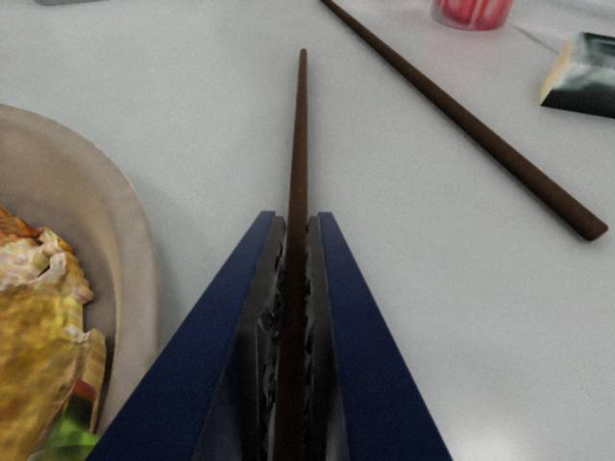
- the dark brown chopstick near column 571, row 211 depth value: 0.117 meters.
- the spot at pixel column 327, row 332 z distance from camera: 0.040 meters.
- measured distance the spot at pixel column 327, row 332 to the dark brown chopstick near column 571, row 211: 0.117 meters.
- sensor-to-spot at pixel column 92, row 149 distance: 0.097 meters.
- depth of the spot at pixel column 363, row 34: 0.201 meters.
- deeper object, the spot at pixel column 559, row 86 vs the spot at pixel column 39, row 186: The spot at pixel column 559, row 86.
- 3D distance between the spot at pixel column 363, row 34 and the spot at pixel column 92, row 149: 0.166 meters.
